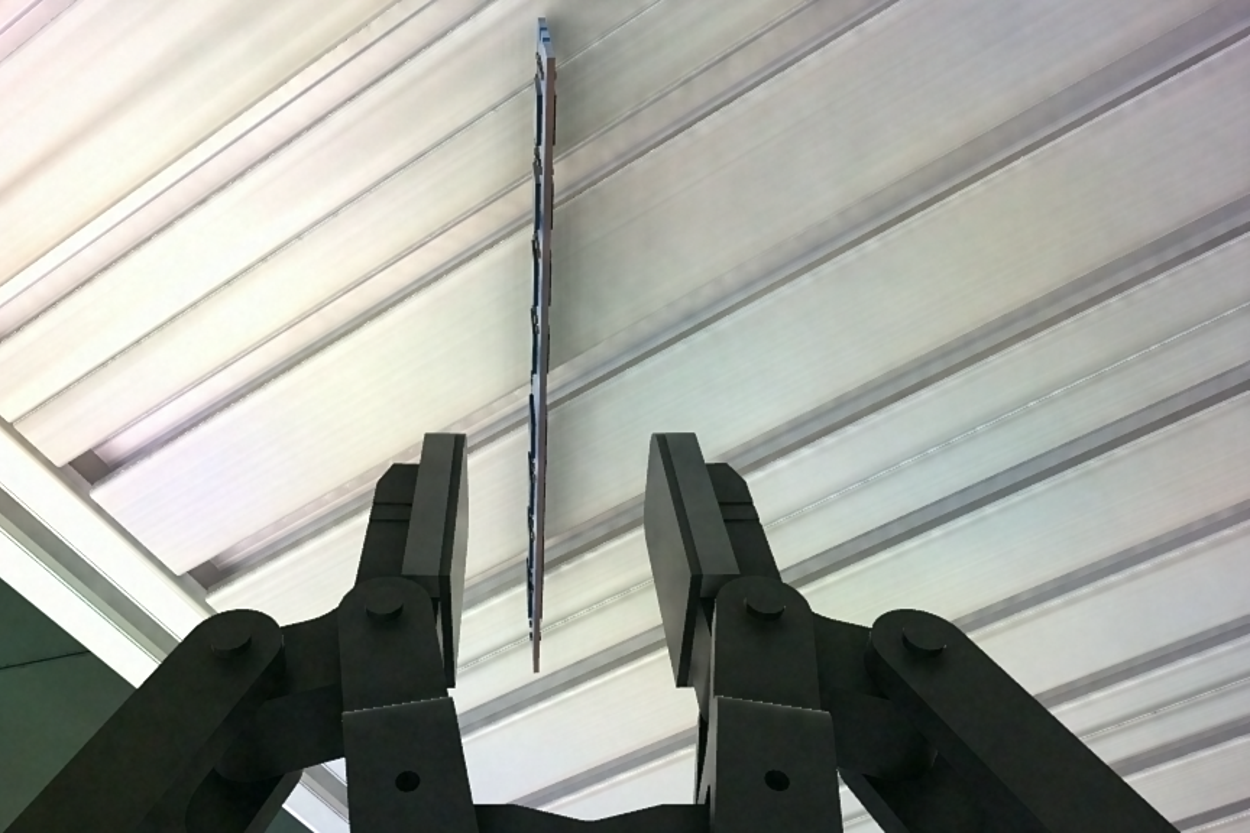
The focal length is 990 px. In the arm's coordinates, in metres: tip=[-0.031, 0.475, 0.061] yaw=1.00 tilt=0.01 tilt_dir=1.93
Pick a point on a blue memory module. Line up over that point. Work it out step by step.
Blue memory module: pixel (549, 120)
Going straight down, the gripper lands at: (547, 339)
Error right in the image ≈ -0.002 m
Error up in the image ≈ 0.055 m
Image right, in the arm's axes = (cos(yaw), sin(yaw)) = (cos(1.00), sin(1.00)) = (0.540, 0.841)
Image up, in the arm's axes = (-sin(yaw), cos(yaw)) = (-0.841, 0.540)
Move = error right * image right + error up * image up = -0.002 * (0.540, 0.841) + 0.055 * (-0.841, 0.540) = (-0.047, 0.028) m
Goal = tip + move = (-0.031, 0.475) + (-0.047, 0.028) = (-0.078, 0.503) m
Length of the move = sqrt((-0.047)^2 + 0.028^2) = 0.055 m
Lined up to begin with (within 0.02 m)? 0.055 >= 0.02, so no
